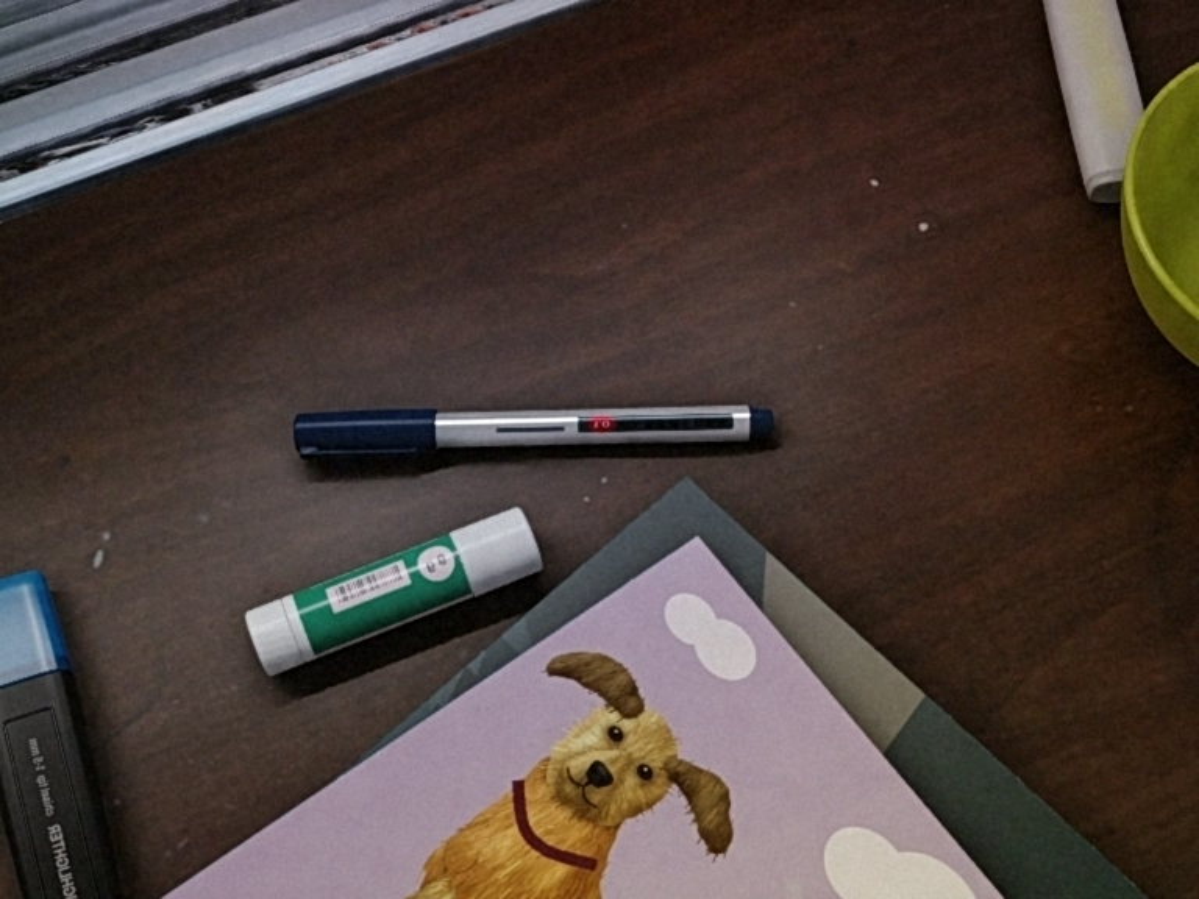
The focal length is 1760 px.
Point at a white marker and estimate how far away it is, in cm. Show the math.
Location: (645, 426)
Edges: (435, 429), (774, 422)
Span in pixels = sqrt((774 - 435)^2 + (429 - 422)^2) = 339 px
Actual span: about 10.0 cm
Distance from the camera = focal length * actual span / span in pixels = 1760 * 10.0 / 339 = 51.9 cm
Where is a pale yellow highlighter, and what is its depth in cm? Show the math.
Location: (1071, 42)
Edges: (1052, 43), (1122, 28)
Span in pixels = sqrt((1122 - 1052)^2 + (43 - 28)^2) = 72 px
Actual span: about 2.3 cm
Distance from the camera = focal length * actual span / span in pixels = 1760 * 2.3 / 72 = 56.2 cm
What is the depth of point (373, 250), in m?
0.557
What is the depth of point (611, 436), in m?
0.518
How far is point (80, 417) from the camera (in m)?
0.533
